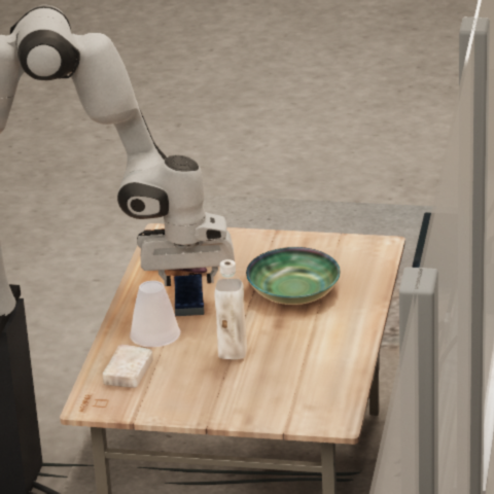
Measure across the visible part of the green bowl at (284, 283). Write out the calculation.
Physical size ≈ 20.0 cm
Edge pixels: (247, 275), (339, 275)
Size in the image = 339 - 247 = 92 px
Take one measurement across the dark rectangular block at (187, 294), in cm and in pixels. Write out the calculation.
Physical size ≈ 5.9 cm
Edge pixels: (175, 295), (202, 294)
Size in the image = sqrt((202 - 175)^2 + (295 - 294)^2) = 27 px
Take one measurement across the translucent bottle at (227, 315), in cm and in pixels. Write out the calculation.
Physical size ≈ 5.9 cm
Edge pixels: (216, 316), (244, 315)
Size in the image = sqrt((244 - 216)^2 + (316 - 315)^2) = 28 px
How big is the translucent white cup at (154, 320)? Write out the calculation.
Physical size ≈ 13.7 cm
Edge pixels: (154, 281), (154, 346)
Size in the image = 346 - 281 = 65 px
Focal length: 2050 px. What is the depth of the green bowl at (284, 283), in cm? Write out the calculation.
Depth = focal length * physical size / size in the image = 2050 * 20.0 / 92 = 445.7 cm
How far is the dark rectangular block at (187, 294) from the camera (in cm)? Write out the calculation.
Depth = focal length * physical size / size in the image = 2050 * 5.9 / 27 = 448.0 cm
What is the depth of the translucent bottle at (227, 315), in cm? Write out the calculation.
Depth = focal length * physical size / size in the image = 2050 * 5.9 / 28 = 432.0 cm
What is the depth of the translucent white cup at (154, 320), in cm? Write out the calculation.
Depth = focal length * physical size / size in the image = 2050 * 13.7 / 65 = 432.1 cm
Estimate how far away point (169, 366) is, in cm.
421.9
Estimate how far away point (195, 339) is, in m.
4.309
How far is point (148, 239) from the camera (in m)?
4.349
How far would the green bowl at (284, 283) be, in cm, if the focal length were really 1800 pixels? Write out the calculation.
Depth = focal length * physical size / size in the image = 1800 * 20.0 / 92 = 391.3 cm
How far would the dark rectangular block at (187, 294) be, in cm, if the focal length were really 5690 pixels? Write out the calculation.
Depth = focal length * physical size / size in the image = 5690 * 5.9 / 27 = 1243.4 cm
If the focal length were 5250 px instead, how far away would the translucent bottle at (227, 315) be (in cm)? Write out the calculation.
Depth = focal length * physical size / size in the image = 5250 * 5.9 / 28 = 1106.3 cm
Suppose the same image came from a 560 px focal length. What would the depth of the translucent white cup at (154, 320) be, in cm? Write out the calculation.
Depth = focal length * physical size / size in the image = 560 * 13.7 / 65 = 118.0 cm
